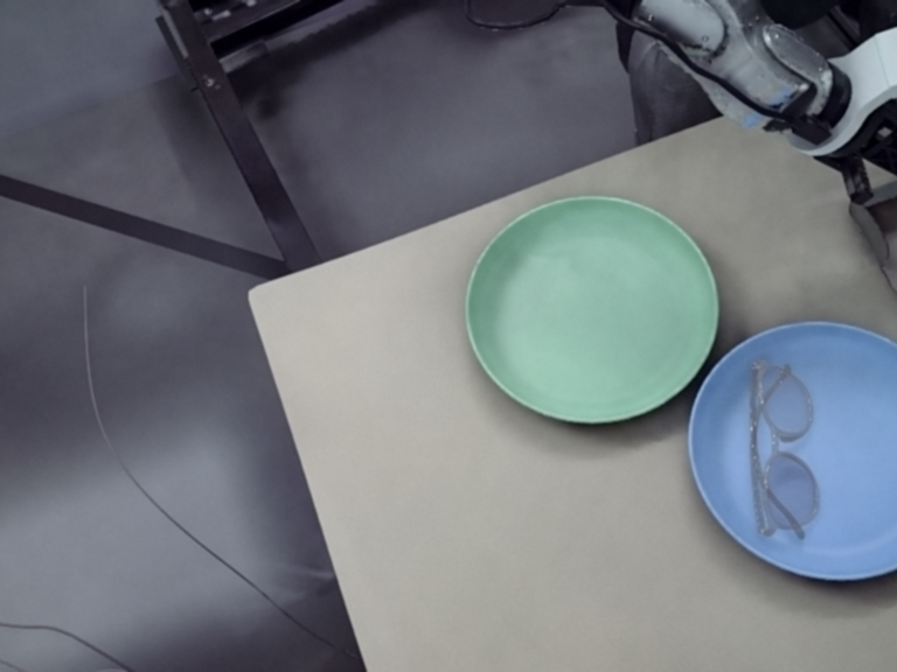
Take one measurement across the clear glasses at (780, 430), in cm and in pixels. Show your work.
Actual size ≈ 12.1 cm
Opposite edges: (776, 366), (788, 529)
Size in the image = √((788 − 776)² + (529 − 366)²) = 163 px
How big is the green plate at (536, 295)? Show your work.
Actual size ≈ 19.1 cm
Opposite edges: (466, 309), (718, 309)
Size in the image = 718 − 466 = 252 px
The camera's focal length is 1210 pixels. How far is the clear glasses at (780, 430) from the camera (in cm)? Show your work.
Depth = focal length × actual size ÷ size in the image = 1210 × 12.1 ÷ 163 = 89.8 cm
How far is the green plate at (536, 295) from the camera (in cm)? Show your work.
Depth = focal length × actual size ÷ size in the image = 1210 × 19.1 ÷ 252 = 91.7 cm
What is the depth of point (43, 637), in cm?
171.0
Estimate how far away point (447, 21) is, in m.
2.056
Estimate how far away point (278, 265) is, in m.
1.906
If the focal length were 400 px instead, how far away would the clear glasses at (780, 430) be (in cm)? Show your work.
Depth = focal length × actual size ÷ size in the image = 400 × 12.1 ÷ 163 = 29.7 cm
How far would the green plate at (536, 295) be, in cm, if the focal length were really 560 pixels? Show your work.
Depth = focal length × actual size ÷ size in the image = 560 × 19.1 ÷ 252 = 42.4 cm
